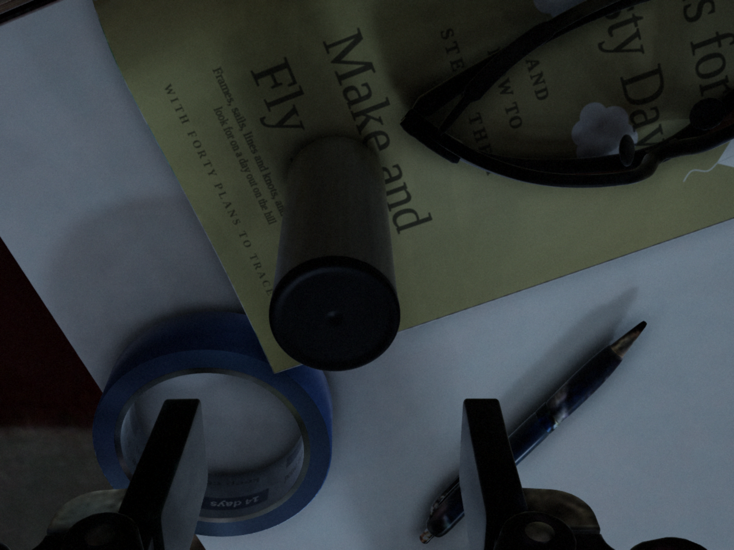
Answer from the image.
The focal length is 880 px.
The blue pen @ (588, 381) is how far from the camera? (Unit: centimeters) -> 34.9 cm.
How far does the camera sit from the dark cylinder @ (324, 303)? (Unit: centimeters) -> 20.7 cm.
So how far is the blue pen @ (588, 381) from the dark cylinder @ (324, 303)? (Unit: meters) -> 0.176 m.
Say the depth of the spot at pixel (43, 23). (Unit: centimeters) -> 28.9 cm.
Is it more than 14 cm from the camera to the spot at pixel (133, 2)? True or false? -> True.
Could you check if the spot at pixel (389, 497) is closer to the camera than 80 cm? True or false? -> True.
